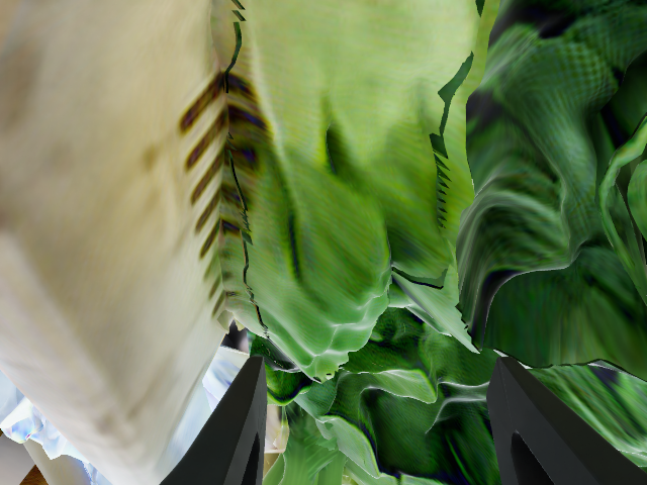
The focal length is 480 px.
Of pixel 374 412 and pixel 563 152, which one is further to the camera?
pixel 374 412

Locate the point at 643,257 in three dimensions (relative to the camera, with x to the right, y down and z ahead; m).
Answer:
(0.098, 0.004, 0.149)

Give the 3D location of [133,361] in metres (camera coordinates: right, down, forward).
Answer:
(-0.046, 0.029, 0.117)

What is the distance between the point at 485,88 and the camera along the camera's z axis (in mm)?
120

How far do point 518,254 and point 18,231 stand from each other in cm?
14.1

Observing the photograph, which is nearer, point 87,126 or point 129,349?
point 87,126

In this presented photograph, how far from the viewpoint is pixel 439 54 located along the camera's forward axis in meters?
0.10

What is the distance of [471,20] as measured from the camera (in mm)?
96

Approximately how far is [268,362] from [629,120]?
18.2cm

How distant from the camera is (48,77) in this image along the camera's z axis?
60 mm

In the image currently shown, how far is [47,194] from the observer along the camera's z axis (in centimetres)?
7.3

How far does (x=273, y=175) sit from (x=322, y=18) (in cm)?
4.6

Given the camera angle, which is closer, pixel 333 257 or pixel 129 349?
pixel 129 349

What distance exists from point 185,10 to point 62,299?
0.06 m

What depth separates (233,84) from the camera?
0.408 feet

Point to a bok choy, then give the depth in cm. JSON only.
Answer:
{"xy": [348, 171], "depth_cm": 13.2}

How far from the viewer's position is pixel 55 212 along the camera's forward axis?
0.250 ft

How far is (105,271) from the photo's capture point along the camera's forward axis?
0.10 metres
